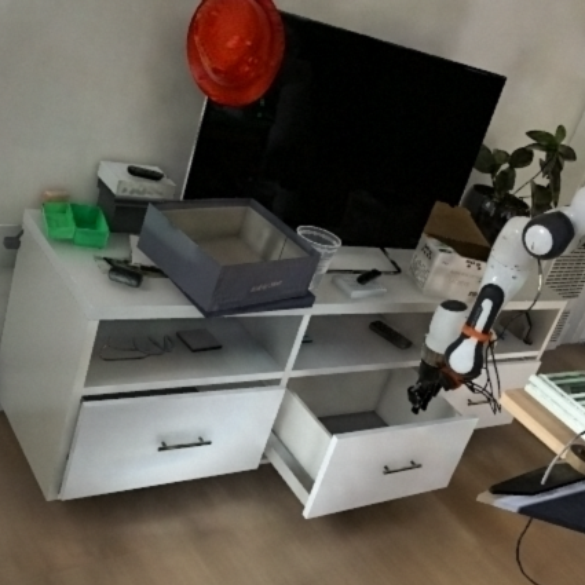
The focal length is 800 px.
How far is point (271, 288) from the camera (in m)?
1.814
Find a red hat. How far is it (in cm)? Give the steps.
Position in the image: (227, 48)
Opposite edges: (187, 52), (283, 52)
Size in the image = 283 − 187 = 96 px
Actual size ≈ 22.3 cm
Depth = focal length × actual size ÷ size in the image = 800 × 22.3 ÷ 96 = 185.8 cm
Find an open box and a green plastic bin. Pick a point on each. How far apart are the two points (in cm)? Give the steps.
Open box: at (208, 249), depth ≈ 192.4 cm
Green plastic bin: at (76, 216), depth ≈ 191.4 cm
Gap across the image ≈ 32.4 cm
Depth gap = 192.4 − 191.4 = 1.0 cm
Straight-line distance = √(gap across the image² + depth gap²) = √(32.4² + 1.0²) = 32.4 cm
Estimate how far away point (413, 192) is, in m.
2.379
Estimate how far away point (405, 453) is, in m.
2.131
